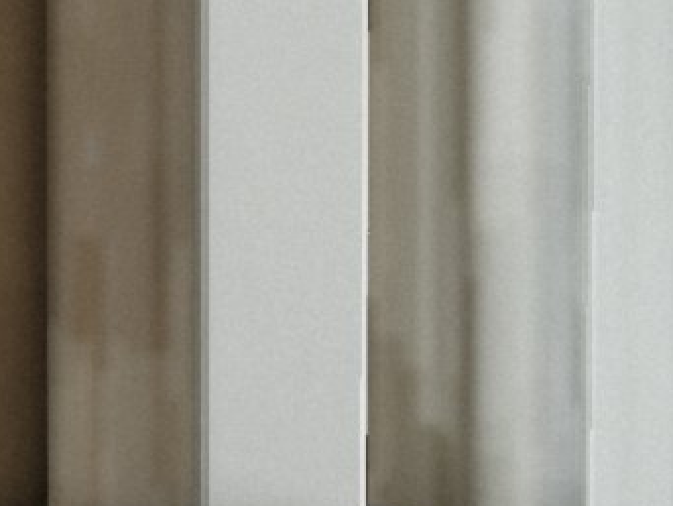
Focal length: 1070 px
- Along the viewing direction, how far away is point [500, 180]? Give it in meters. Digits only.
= 0.140
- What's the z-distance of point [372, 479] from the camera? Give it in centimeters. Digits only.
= 16.6
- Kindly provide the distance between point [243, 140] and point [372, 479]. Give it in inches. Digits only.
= 3.2
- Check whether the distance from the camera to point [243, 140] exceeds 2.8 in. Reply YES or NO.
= YES.
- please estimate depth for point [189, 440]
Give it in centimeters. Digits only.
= 10.2
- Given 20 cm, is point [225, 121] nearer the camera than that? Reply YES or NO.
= YES.
